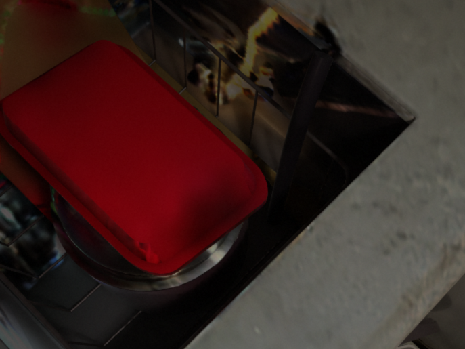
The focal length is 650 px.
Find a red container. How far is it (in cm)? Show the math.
Location: (171, 179)
Endpoints: (48, 70), (219, 239)
Size in pixels = √((219 − 48)² + (239 − 70)²) = 240 px
Real size ≈ 19.2 cm
Depth = focal length × real size / size in pixels = 650 × 19.2 / 240 = 52.0 cm
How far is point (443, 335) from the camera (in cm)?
114.6
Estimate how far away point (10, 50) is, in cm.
63.0
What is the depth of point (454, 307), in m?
1.00
